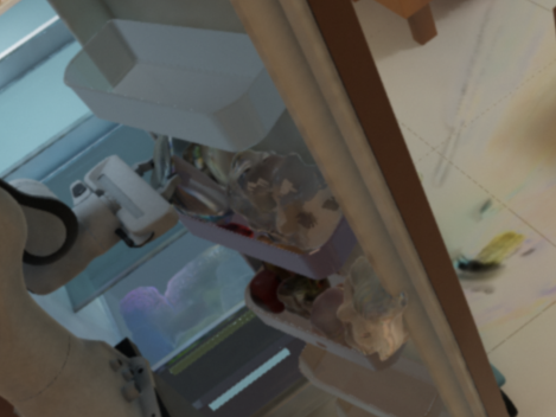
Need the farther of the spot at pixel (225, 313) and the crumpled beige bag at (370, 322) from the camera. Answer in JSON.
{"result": "spot at pixel (225, 313)"}
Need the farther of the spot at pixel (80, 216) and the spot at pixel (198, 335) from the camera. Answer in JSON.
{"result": "spot at pixel (198, 335)"}
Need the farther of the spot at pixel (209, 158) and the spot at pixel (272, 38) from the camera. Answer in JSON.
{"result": "spot at pixel (209, 158)"}
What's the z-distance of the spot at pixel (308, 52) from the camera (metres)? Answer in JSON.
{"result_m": 0.88}
